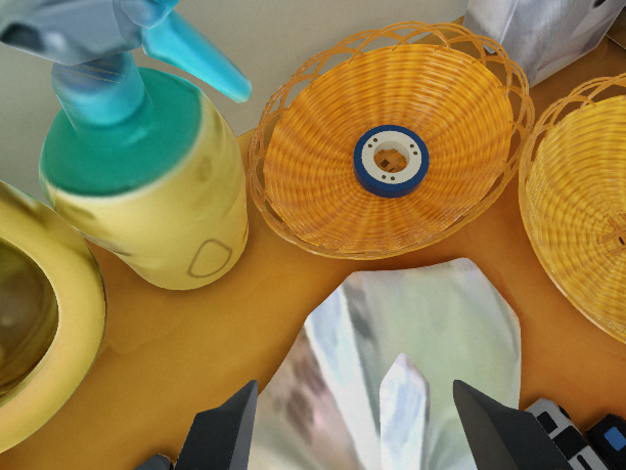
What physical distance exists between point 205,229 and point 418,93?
0.205m

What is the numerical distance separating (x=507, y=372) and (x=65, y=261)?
237 mm

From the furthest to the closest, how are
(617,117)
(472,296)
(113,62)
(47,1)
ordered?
(617,117), (472,296), (113,62), (47,1)

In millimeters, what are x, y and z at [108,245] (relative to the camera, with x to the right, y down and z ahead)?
(-100, 5, 259)

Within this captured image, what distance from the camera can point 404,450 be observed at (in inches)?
8.16

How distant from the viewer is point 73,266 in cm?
25.2

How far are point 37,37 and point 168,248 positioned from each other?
0.113 meters

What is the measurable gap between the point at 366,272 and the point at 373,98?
0.135m

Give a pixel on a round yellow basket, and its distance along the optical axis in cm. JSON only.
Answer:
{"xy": [607, 177], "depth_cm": 37.0}

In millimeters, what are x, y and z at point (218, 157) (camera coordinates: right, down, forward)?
(-45, -37, 252)

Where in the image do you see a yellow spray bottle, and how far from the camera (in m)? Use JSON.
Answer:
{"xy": [154, 210], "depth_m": 0.238}

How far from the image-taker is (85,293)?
256 millimetres

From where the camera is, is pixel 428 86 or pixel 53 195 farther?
pixel 428 86

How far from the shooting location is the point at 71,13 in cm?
17.8

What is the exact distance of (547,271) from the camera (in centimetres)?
28.5

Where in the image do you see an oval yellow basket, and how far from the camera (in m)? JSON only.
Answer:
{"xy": [440, 93], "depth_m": 0.383}

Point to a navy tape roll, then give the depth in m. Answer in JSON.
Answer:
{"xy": [390, 137], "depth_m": 0.366}

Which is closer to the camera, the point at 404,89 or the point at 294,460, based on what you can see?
the point at 294,460

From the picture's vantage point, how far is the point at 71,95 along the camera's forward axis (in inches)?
8.00

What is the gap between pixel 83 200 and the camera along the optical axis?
232 millimetres

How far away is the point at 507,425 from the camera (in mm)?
133
